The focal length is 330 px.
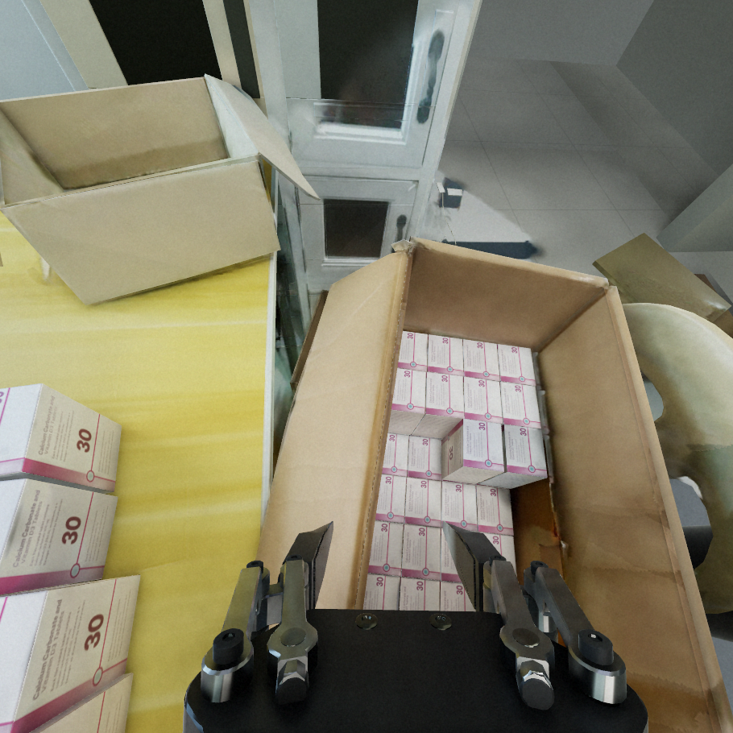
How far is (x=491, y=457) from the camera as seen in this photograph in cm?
39.2

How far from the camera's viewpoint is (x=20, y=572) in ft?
0.63

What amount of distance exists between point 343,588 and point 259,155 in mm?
415

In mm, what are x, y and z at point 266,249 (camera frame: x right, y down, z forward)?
(-123, -142, 411)

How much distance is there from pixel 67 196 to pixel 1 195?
0.05m

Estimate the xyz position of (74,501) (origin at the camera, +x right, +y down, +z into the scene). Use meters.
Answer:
(-0.210, 0.098, 0.236)

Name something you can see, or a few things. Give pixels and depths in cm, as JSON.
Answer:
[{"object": "empty carton", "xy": [126, 185], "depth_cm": 32.7}, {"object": "medicine box", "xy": [523, 462], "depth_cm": 39.1}]

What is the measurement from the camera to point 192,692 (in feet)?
0.21

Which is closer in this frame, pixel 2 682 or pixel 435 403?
pixel 2 682

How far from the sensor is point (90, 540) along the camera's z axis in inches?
9.73

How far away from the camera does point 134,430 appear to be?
1.024 feet

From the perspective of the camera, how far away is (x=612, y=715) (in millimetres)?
59

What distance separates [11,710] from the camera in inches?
6.03

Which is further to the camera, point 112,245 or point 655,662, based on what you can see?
point 112,245

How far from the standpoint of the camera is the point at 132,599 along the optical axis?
0.24 metres

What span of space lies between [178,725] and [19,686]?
117 mm

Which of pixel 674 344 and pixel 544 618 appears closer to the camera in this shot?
pixel 544 618

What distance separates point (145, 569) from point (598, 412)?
438 mm
